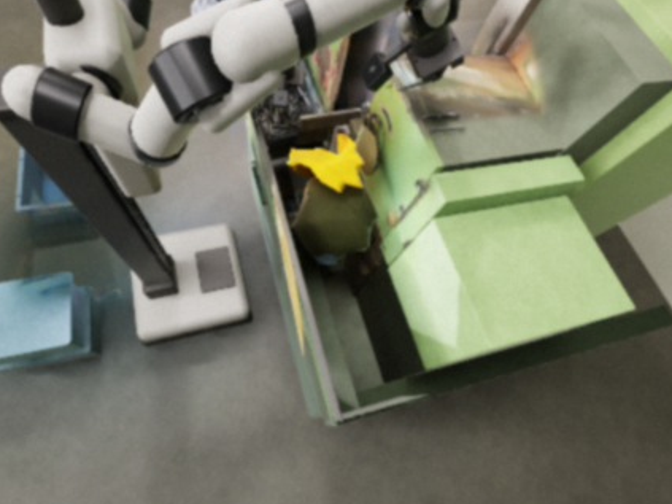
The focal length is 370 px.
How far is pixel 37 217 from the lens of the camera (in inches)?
67.28

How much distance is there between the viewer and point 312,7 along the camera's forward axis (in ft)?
1.251

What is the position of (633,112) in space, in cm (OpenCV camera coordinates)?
(50.3, -23.9, 69.5)

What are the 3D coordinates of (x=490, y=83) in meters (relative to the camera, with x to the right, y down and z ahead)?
(0.304, -0.338, 0.789)

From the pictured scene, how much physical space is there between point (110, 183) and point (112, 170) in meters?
0.108

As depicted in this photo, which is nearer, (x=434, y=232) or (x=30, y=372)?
(x=434, y=232)

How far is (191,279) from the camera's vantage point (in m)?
1.588

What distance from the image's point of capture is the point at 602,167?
0.798 meters

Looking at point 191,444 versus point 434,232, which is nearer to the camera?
point 434,232

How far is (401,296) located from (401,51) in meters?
0.483

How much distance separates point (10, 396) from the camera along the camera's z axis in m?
1.439

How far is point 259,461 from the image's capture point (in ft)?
4.972

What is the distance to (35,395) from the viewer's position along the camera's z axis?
1.459 meters

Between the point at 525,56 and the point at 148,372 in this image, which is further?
the point at 148,372

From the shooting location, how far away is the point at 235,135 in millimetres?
2184

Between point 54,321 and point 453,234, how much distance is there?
1412mm

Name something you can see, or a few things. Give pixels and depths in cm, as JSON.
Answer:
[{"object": "yellow cloth rag", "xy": [339, 175], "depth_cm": 80.1}]

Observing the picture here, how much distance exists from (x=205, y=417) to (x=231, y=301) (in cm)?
50.9
